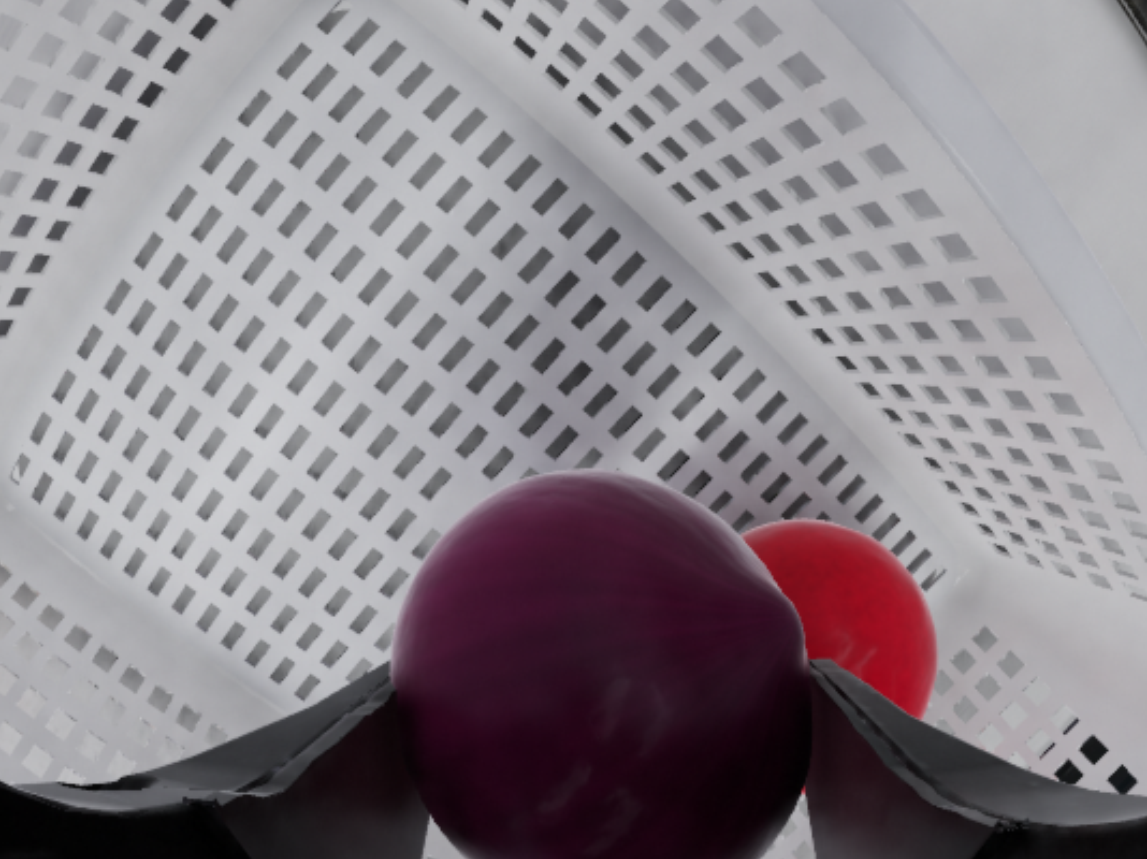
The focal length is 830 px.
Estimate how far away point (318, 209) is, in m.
0.193
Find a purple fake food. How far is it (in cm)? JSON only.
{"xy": [681, 694], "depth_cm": 10.7}
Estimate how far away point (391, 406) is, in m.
0.217
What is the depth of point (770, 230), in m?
0.176
